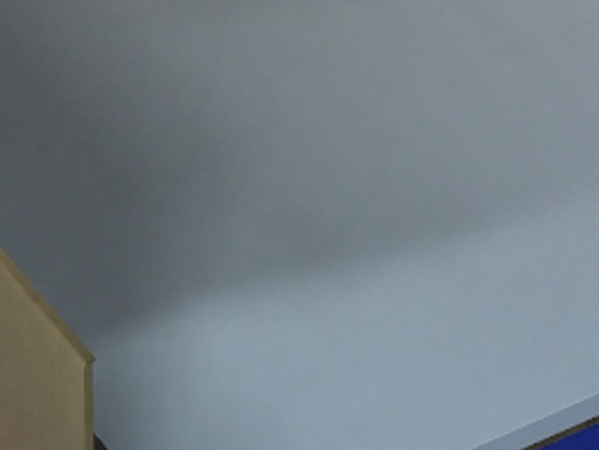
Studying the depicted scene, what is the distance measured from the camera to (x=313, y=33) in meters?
2.469

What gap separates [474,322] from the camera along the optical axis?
2.342 m

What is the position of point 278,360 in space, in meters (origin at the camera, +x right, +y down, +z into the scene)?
(-0.008, 0.052, 2.327)

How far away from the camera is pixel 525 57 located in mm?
2458

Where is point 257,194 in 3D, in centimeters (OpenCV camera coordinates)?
(-1.7, -1.2, 239.7)

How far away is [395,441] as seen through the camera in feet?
7.525

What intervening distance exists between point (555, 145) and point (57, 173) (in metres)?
0.200

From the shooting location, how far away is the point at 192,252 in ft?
7.780

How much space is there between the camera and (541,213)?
2.389m

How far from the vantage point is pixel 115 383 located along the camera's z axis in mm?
2317

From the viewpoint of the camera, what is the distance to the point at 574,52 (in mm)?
2461

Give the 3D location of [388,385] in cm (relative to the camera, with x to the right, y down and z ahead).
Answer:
(3.4, 6.2, 231.6)

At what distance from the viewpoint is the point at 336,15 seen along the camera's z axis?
247.8 cm

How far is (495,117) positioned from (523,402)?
0.164m
